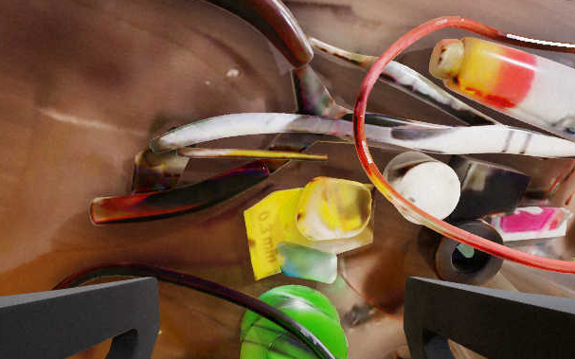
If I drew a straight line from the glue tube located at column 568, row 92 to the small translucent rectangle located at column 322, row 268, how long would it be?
12.7cm.

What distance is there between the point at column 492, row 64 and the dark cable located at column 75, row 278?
19.9cm.

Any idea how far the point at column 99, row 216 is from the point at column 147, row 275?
3.3cm.

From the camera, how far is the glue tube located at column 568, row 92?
16.6cm.

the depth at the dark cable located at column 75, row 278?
18.7cm.

